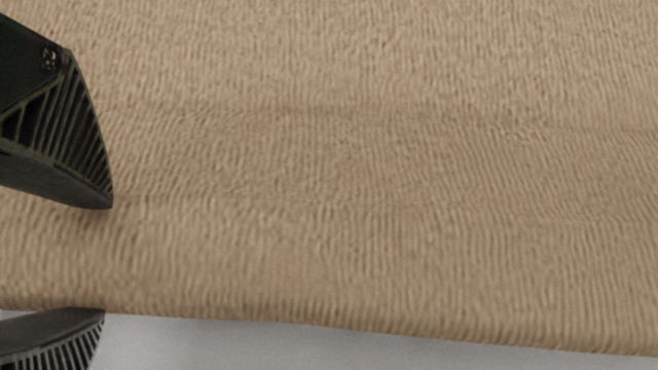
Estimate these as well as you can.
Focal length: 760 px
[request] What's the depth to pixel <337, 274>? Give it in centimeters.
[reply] 19.9
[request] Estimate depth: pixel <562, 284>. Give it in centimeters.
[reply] 20.3
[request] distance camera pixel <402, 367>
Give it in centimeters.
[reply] 22.8
